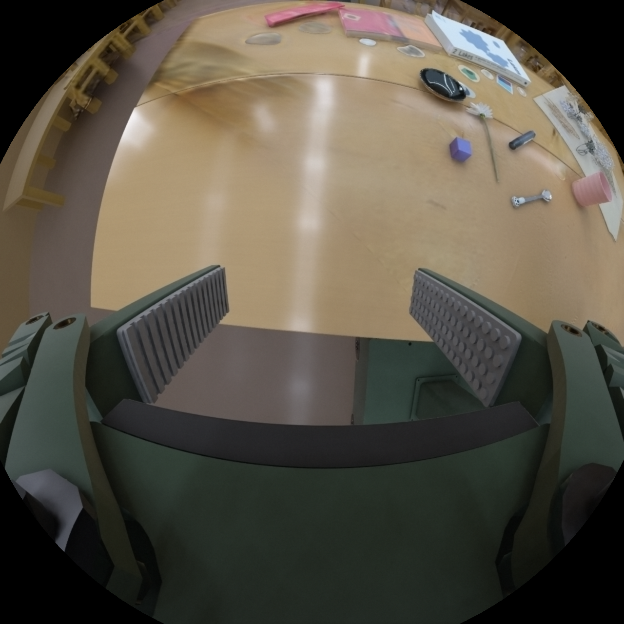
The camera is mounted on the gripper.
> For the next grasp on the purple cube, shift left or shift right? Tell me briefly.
right
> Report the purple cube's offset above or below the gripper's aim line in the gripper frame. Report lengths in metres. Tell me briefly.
That's 0.179 meters up, gripper frame.
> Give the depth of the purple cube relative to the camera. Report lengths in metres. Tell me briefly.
Approximately 0.273 meters.
